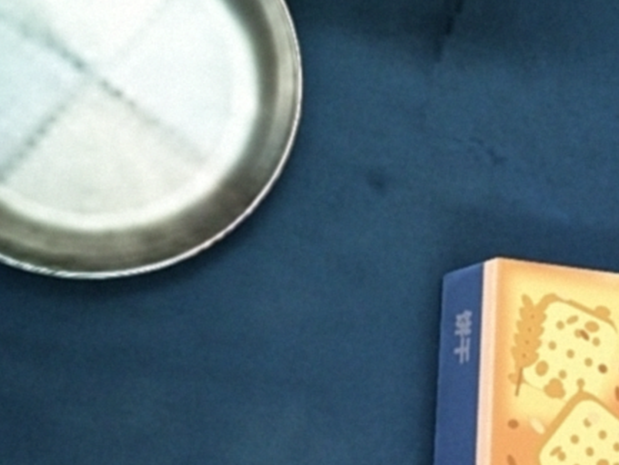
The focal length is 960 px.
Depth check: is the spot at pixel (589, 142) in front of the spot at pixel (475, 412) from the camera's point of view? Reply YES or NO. NO
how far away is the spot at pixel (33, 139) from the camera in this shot ~0.321 m
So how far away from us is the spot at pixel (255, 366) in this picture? ~0.329 m
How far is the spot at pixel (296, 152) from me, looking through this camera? ~0.345 m
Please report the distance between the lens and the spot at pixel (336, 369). ~0.336 m
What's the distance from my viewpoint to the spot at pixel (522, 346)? ~0.303 m
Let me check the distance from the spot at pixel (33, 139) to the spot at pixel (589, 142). ~0.209 m
